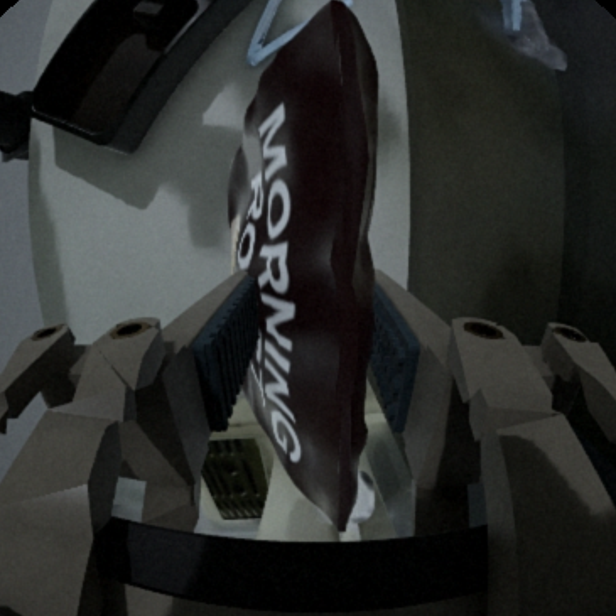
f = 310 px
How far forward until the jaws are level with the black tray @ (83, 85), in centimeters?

20.4

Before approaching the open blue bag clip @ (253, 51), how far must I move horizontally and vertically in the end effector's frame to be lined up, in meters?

left by 0.055; up by 0.197

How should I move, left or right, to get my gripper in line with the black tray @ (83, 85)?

left

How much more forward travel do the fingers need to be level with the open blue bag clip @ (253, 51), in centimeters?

21.0

